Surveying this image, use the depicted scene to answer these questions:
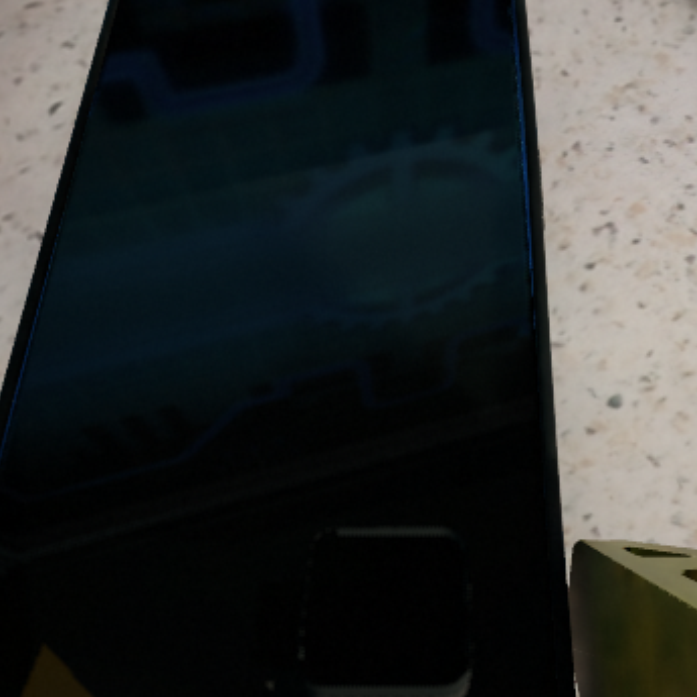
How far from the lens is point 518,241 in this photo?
9.7 cm

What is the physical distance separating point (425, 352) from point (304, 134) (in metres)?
0.044

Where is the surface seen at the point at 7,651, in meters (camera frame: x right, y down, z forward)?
(-0.038, 0.035, 0.077)

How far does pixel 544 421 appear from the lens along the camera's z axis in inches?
3.17

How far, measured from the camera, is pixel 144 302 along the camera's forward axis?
9.9cm

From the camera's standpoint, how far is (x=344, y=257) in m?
0.099

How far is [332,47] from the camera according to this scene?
0.120 metres

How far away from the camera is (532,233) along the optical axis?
9.5 centimetres

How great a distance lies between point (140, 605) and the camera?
0.078m

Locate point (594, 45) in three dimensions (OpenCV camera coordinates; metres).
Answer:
(0.067, -0.080, 0.179)

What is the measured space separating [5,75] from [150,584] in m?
0.169

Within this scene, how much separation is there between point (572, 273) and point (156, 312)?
94 mm

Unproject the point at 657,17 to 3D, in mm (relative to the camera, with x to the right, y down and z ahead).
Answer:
(85, -89, 181)

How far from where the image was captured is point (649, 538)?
11.8cm

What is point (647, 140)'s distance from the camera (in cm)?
16.2
